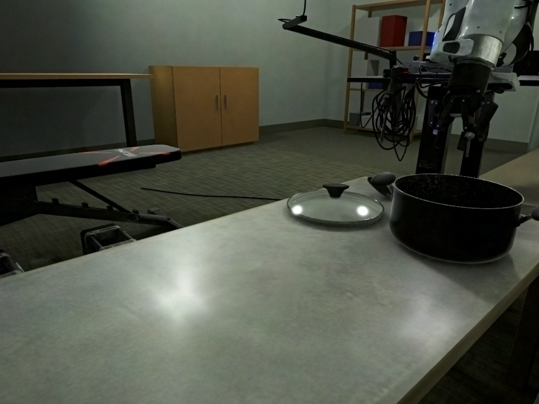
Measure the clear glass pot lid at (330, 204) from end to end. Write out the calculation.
Actual size ~ 23.2 cm
Opposite edges: (286, 202), (384, 208)
Size in pixels = sqrt((384 - 286)**2 + (208 - 202)**2) = 98 px
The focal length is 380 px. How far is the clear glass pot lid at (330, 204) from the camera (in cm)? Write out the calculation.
Depth = focal length * actual size / size in pixels = 380 * 23.2 / 98 = 90.0 cm
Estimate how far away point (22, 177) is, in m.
1.372
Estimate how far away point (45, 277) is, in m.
0.620
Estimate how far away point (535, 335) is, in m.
0.915
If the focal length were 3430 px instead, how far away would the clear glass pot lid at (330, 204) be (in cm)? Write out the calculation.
Depth = focal length * actual size / size in pixels = 3430 * 23.2 / 98 = 812.0 cm
